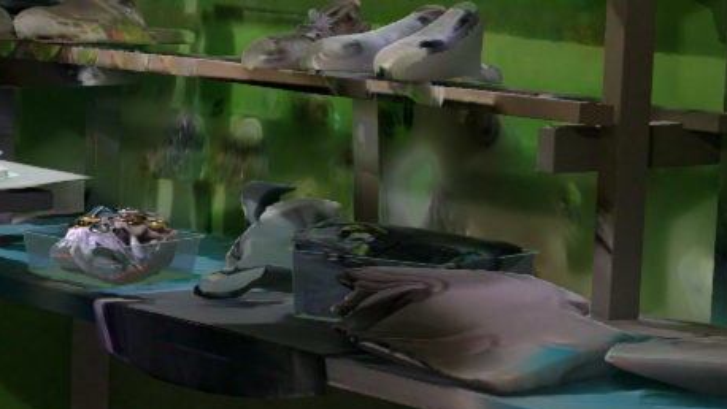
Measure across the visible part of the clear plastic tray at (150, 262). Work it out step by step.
Actual span ≈ 18.5 cm
Edges: (27, 252), (194, 262)
Span in pixels = √((194 − 27)² + (262 − 252)²) = 167 px
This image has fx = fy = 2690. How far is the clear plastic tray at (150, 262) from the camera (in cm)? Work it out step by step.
Distance from the camera = focal length × actual span / span in pixels = 2690 × 18.5 / 167 = 298.0 cm
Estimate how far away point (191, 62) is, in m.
2.899
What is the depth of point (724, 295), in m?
2.643
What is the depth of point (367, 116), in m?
3.042
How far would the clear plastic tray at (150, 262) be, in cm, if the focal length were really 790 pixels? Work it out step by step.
Distance from the camera = focal length × actual span / span in pixels = 790 × 18.5 / 167 = 87.5 cm
